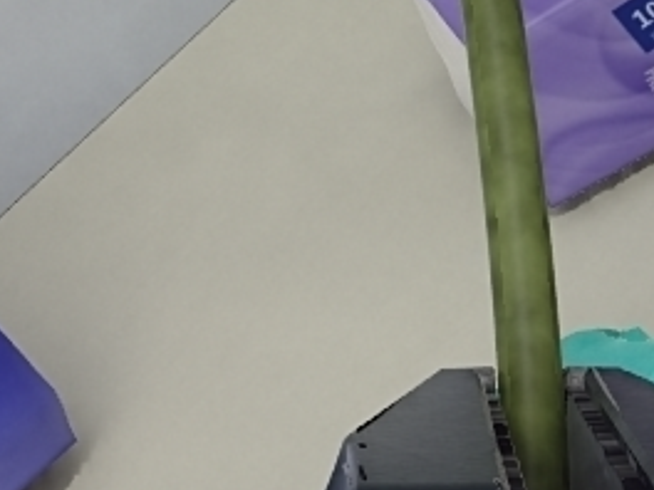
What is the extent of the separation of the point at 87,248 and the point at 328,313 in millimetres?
141

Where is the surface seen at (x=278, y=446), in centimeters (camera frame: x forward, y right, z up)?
(48.2, -1.4, -5.8)

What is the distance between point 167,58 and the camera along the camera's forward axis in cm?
73.2

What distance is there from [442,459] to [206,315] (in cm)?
47.5

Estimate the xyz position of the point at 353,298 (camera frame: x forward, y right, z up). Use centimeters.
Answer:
(52.2, 0.8, -1.7)

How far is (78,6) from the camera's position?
0.701 m

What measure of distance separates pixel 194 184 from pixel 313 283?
10.7 centimetres

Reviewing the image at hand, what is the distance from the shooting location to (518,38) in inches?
4.48

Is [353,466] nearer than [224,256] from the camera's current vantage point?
Yes

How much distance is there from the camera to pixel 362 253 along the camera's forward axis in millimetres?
539

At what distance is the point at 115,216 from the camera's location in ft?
2.098

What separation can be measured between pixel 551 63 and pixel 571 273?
0.200 feet

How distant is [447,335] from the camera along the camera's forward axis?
48.5cm

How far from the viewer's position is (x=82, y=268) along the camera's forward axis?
2.032 ft

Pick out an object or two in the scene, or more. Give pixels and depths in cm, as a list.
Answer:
- olive green hanger (536, 327): 10.5 cm

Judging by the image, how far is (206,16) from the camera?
74.3cm
